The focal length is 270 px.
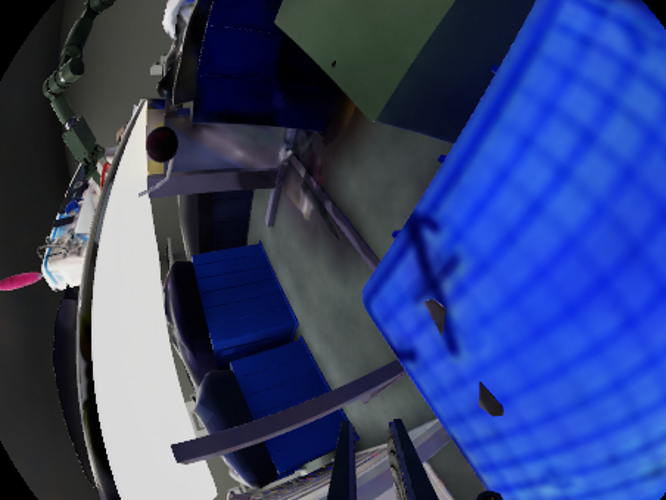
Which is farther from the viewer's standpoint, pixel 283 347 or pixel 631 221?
pixel 283 347

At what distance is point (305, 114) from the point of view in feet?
2.798

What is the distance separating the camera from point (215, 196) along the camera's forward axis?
163.2 cm

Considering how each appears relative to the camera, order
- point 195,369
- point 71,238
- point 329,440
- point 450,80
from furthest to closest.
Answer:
point 195,369 > point 329,440 > point 71,238 > point 450,80

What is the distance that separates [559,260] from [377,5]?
0.353 m

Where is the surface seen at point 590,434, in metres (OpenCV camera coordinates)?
(0.174, 0.125, 0.091)

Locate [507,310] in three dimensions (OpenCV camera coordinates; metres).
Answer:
(0.120, 0.041, 0.156)

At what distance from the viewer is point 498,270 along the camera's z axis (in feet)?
0.528

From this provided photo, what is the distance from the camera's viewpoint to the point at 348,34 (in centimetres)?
30.0

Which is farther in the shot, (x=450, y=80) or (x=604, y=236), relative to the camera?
(x=450, y=80)

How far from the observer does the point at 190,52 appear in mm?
549

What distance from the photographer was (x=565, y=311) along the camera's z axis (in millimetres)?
120

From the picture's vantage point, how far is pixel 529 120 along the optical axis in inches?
4.90

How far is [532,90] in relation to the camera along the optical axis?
11.7 cm

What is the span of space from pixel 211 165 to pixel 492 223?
127.8 centimetres

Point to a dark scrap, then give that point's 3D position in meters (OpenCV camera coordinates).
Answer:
[492, 406], at (0.126, 0.124, 0.163)

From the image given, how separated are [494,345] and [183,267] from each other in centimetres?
154.1

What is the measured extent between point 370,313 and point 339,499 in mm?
221
